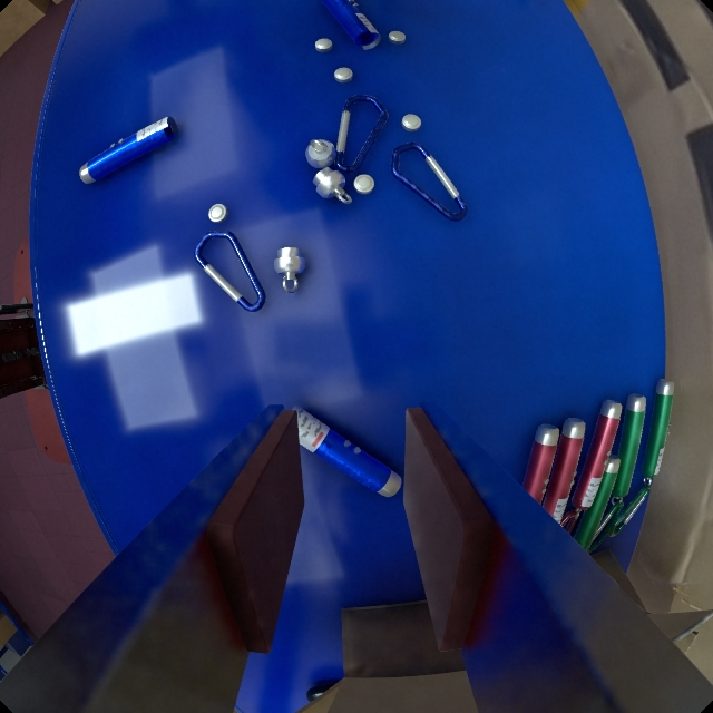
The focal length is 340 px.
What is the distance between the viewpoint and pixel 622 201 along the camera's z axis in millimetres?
140

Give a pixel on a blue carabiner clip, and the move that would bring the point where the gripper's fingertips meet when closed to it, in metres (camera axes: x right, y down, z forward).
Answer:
[338, 159], offset (-0.007, -0.110, 0.064)

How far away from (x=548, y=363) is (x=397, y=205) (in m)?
0.107

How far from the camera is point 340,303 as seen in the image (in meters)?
0.148

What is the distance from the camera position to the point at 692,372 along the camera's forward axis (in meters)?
0.137

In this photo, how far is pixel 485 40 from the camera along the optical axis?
0.126 metres

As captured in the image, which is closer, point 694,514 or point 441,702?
point 441,702

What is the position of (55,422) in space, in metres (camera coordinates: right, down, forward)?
(-0.684, 0.150, 0.552)

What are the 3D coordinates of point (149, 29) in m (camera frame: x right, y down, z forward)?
(-0.136, -0.215, 0.119)

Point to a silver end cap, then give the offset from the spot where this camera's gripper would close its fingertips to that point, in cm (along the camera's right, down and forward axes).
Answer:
(284,262), offset (-2.8, -6.0, 6.1)

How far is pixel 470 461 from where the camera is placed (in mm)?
41

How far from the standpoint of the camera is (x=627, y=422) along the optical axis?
151 mm

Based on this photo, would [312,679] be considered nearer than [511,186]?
No

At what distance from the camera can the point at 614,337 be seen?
152mm

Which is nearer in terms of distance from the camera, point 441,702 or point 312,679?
point 441,702

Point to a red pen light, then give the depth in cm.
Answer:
[605,446], 14.7 cm

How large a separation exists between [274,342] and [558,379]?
0.142m

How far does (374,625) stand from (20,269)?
0.936m

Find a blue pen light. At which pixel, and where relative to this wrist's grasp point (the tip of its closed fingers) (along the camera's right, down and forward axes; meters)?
(313, 439), offset (-0.018, 0.013, 0.071)

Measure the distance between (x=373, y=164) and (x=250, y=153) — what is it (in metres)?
0.059

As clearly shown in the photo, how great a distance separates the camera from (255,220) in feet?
0.466

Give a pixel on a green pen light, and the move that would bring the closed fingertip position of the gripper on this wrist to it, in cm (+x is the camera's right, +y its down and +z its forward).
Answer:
[634,409], offset (15.8, 0.8, 7.6)
